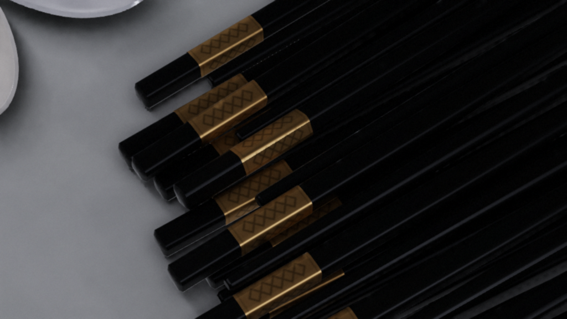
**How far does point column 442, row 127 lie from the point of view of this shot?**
31.5 centimeters

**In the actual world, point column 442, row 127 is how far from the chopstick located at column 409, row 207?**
3.0 centimeters

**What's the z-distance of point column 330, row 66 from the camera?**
33.1 centimeters

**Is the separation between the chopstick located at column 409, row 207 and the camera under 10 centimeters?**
nope

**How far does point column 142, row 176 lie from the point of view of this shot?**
30.6 centimeters

